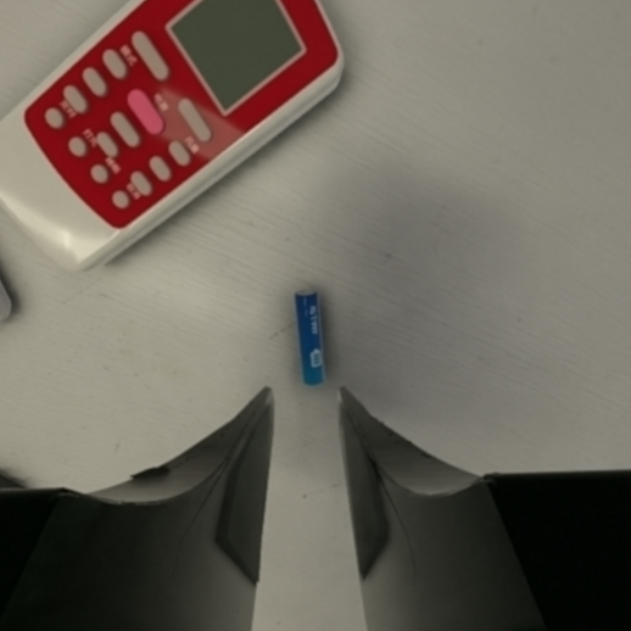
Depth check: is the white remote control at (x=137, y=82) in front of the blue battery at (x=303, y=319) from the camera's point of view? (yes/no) Yes.
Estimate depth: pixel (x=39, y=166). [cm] Roughly 11.9 centimetres.
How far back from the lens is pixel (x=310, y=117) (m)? Roughly 0.135 metres.
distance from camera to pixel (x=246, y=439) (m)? Roughly 0.092 metres.
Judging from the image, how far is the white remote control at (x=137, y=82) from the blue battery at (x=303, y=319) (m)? Roughly 0.099 metres.
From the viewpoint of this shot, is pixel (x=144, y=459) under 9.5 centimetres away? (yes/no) No.
